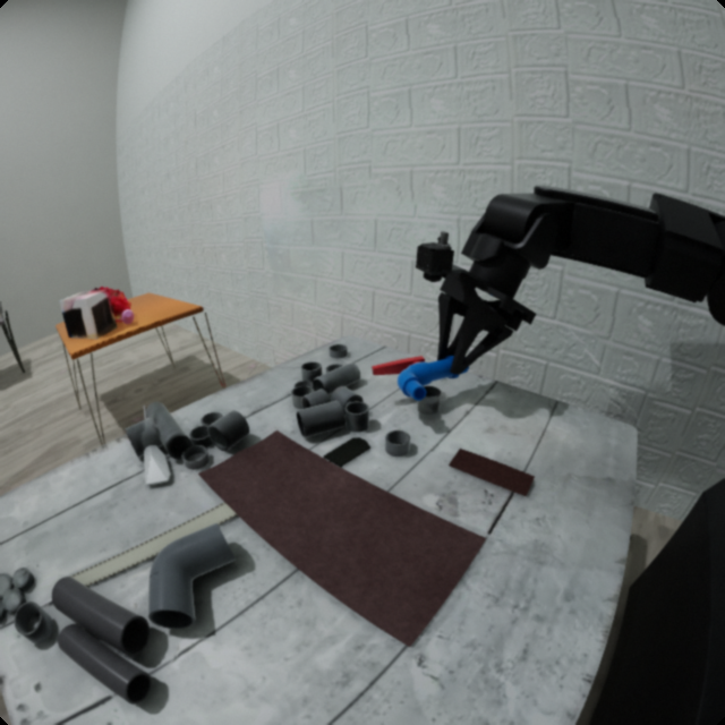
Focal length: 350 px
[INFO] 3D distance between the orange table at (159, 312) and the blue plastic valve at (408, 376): 29.8 inches.
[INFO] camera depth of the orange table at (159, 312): 31.7 inches.
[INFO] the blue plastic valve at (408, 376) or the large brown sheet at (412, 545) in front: The large brown sheet.
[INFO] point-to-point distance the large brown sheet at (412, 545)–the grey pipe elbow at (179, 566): 6.3 inches.
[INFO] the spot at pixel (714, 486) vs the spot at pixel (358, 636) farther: The spot at pixel (714, 486).
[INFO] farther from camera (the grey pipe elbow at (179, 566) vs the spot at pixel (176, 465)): The spot at pixel (176, 465).
